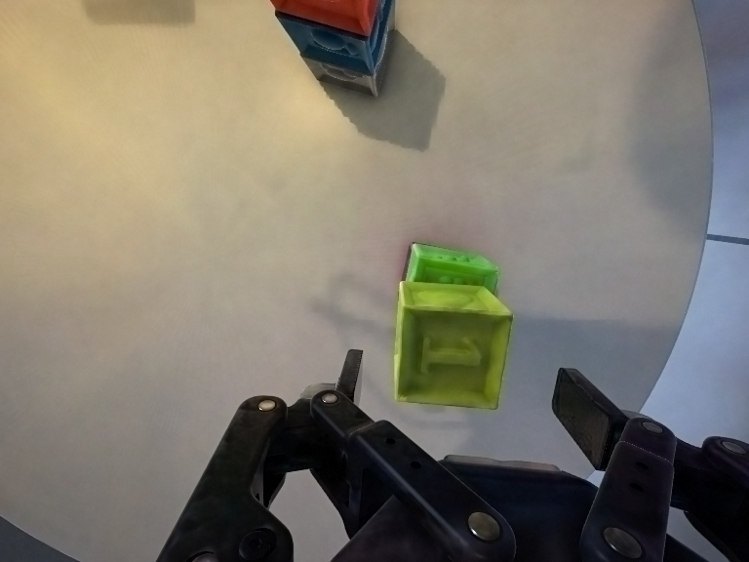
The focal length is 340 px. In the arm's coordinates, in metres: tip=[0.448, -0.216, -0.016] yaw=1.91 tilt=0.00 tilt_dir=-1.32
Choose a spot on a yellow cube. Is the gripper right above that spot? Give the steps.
Yellow cube: at (449, 327)
Going straight down, the gripper lands at: (449, 356)
Error right in the picture ≈ -0.002 m
Error up in the picture ≈ 0.016 m
Picture right, in the arm's axes = (cos(yaw), sin(yaw)) = (cos(1.91), sin(1.91)) = (-0.333, 0.943)
Picture up, in the arm's axes = (-sin(yaw), cos(yaw)) = (-0.943, -0.333)
Move = error right × picture right + error up × picture up = -0.002 × (-0.333, 0.943) + 0.016 × (-0.943, -0.333) = (-0.014, -0.007) m
Goal = tip + move = (0.448, -0.216) + (-0.014, -0.007) = (0.434, -0.223) m
Length of the move = √((-0.014)² + (-0.007)²) = 0.016 m
Lined up (within 0.02 m)? 0.016 < 0.02, so yes
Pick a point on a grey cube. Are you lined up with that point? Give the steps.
Grey cube: at (372, 84)
Going straight down, the gripper lands at: (449, 356)
Error right in the picture ≈ -0.057 m
Error up in the picture ≈ 0.159 m
Picture right, in the arm's axes = (cos(yaw), sin(yaw)) = (cos(1.91), sin(1.91)) = (-0.333, 0.943)
Picture up, in the arm's axes = (-sin(yaw), cos(yaw)) = (-0.943, -0.333)
Move = error right × picture right + error up × picture up = -0.057 × (-0.333, 0.943) + 0.159 × (-0.943, -0.333) = (-0.131, -0.107) m
Goal = tip + move = (0.448, -0.216) + (-0.131, -0.107) = (0.317, -0.323) m
Length of the move = √((-0.131)² + (-0.107)²) = 0.169 m
Lined up (within 0.02 m)? 0.169 ≥ 0.02, so no
